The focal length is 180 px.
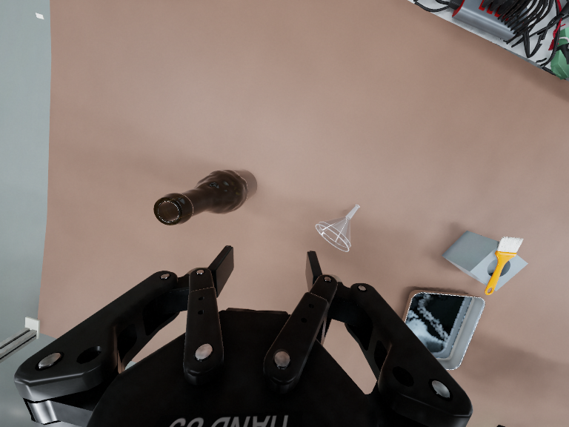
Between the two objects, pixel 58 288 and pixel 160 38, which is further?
pixel 58 288

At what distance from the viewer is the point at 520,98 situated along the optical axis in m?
0.403

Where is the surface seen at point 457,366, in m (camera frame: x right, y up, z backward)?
(0.533, -0.471, -0.555)

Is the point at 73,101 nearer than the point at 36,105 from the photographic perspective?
Yes

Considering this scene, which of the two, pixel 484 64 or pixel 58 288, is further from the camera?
pixel 58 288

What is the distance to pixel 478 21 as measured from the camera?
1.177 feet

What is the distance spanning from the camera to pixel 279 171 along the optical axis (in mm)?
452

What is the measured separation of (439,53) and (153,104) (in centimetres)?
64.6

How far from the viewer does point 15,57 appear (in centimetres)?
103.2

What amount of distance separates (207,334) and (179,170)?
484mm

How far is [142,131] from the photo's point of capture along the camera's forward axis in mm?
437

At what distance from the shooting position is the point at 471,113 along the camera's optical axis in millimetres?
412

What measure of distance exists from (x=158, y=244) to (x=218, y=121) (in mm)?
371

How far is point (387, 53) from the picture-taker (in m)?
0.388

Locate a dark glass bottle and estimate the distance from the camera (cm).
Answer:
[207, 199], 22.7 cm

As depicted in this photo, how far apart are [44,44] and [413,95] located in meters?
1.877

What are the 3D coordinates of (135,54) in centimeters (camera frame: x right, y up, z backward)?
(-33.0, 35.1, -39.8)

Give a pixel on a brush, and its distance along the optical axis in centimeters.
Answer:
(513,245), 39.6 centimeters

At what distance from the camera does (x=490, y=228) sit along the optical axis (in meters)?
0.476
